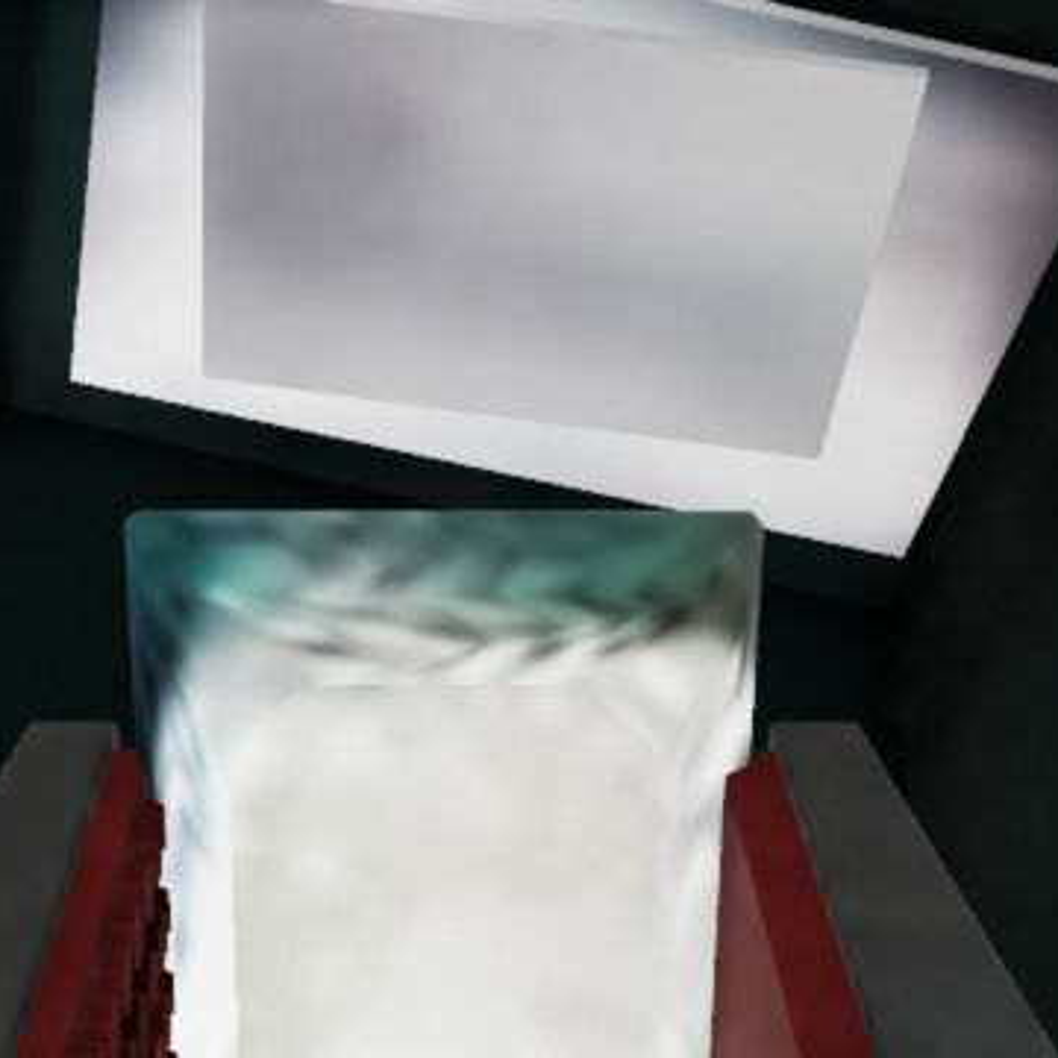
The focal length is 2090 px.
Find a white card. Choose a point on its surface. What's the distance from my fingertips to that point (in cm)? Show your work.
Where the fingertips would meet: pixel (444, 935), depth ≈ 11.4 cm
White card: pixel (354, 236), depth ≈ 18.1 cm
Ahead = object depth - fingertip depth = 18.1 - 11.4 = 6.7 cm
Right of the fingertips ≈ -0.8 cm
Down from the fingertips ≈ -4.7 cm
Distance = √(ahead² + right² + down²) = √(6.7² + (-0.8)² + (-4.7)²) = 8.2 cm
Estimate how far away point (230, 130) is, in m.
0.175
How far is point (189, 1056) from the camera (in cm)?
11.4
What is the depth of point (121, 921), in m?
0.098
